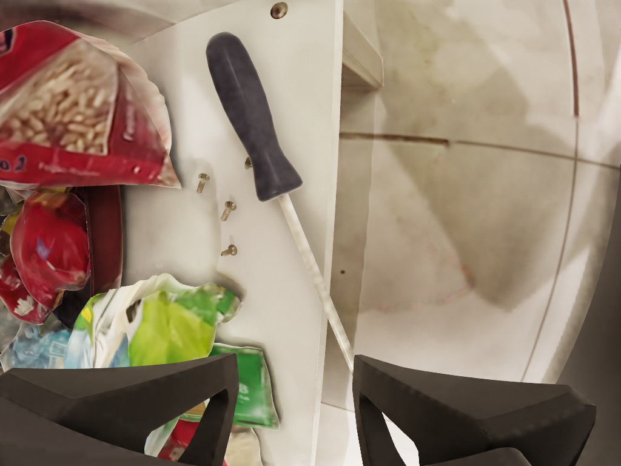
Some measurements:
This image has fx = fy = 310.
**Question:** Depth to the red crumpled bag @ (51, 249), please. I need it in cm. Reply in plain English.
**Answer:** The camera is separated from the red crumpled bag @ (51, 249) by 22.1 centimetres.

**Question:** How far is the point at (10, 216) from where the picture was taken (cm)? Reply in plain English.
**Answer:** In this image, the depth of the point at (10, 216) is roughly 31.1 centimetres.

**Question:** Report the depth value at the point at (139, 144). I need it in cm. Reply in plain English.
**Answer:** Judging by eye, the point at (139, 144) is 17.1 centimetres from the camera.

